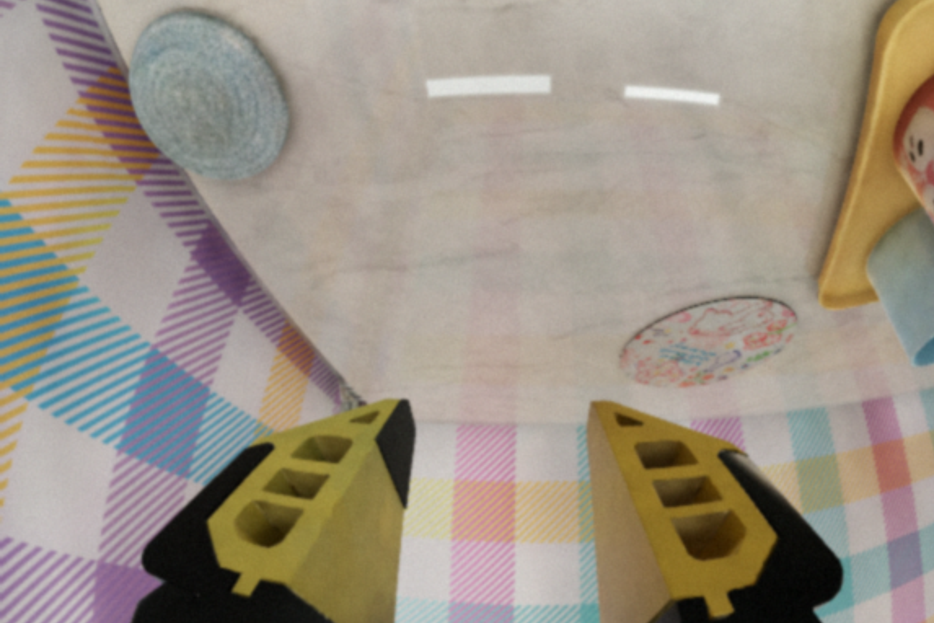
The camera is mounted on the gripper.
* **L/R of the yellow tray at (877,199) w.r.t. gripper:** right
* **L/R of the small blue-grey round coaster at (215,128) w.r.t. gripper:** left
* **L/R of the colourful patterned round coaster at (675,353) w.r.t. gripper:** right
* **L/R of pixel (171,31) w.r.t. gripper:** left
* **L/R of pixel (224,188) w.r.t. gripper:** left
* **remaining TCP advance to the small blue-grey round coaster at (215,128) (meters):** 0.13
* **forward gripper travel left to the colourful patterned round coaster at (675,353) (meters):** 0.23
